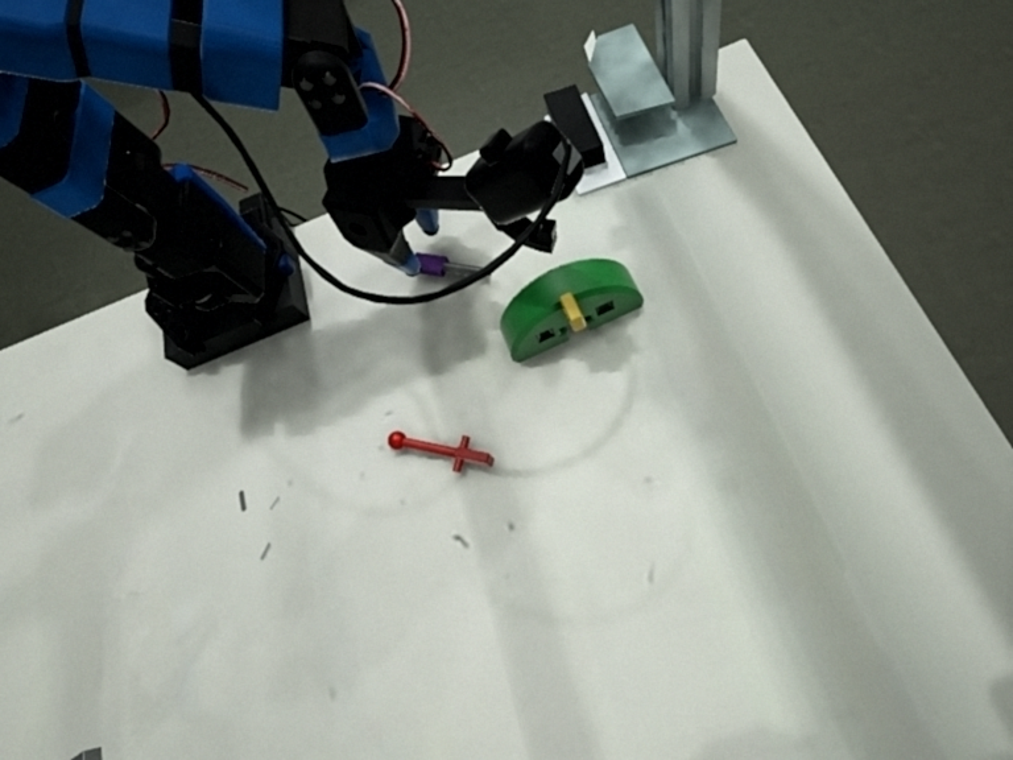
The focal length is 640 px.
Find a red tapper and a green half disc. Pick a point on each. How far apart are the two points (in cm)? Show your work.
Red tapper: pixel (467, 455), depth ~ 37.0 cm
Green half disc: pixel (603, 285), depth ~ 35.8 cm
Offset across the image ~ 12.3 cm
Depth offset = 37.0 - 35.8 = 1.2 cm
Total distance = sqrt(offset across the image**2 + depth offset**2) = sqrt(12.3**2 + 1.2**2) = 12.4 cm
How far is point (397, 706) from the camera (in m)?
0.342
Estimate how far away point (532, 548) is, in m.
0.354
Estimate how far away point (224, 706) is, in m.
0.366
